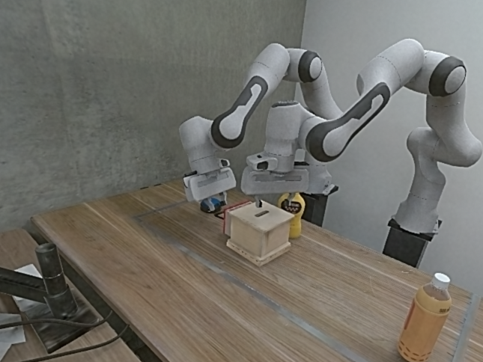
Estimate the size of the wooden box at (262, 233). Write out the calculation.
Real size ≈ 18.8 cm
Endpoints: (230, 229), (288, 237)
Size in pixels = √((288 - 230)² + (237 - 229)²) = 59 px
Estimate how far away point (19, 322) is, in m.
0.584
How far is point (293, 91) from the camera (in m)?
1.940
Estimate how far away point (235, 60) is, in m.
1.492
